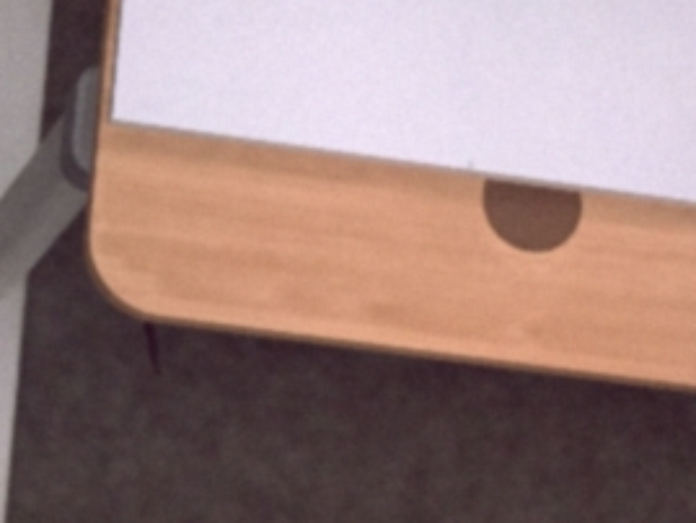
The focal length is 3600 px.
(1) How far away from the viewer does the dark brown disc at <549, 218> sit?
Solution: 6.6 feet.
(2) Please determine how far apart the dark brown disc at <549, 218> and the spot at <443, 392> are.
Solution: 2.1 feet.
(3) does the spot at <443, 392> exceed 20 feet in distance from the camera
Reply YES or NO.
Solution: NO.
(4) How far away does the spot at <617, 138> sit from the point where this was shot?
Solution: 6.6 feet.
